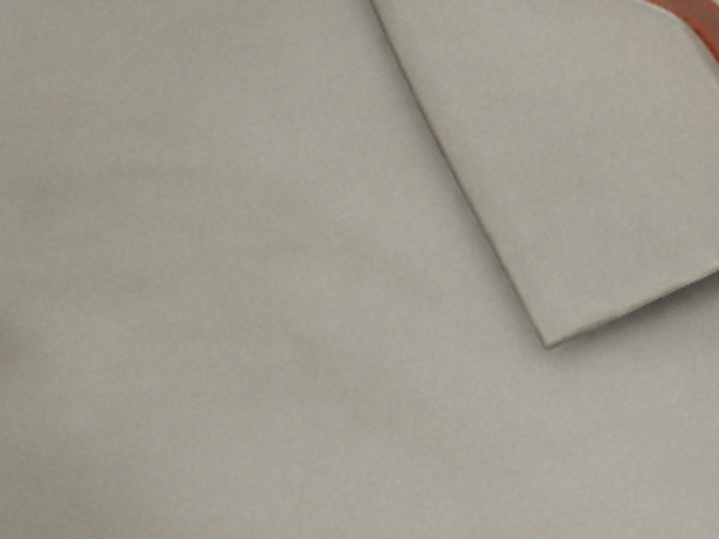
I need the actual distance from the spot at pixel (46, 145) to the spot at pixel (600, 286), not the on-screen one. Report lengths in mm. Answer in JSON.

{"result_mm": 170}

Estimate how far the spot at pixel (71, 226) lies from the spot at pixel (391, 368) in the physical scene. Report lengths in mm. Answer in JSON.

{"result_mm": 105}

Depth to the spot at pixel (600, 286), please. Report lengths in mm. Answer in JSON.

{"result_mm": 261}

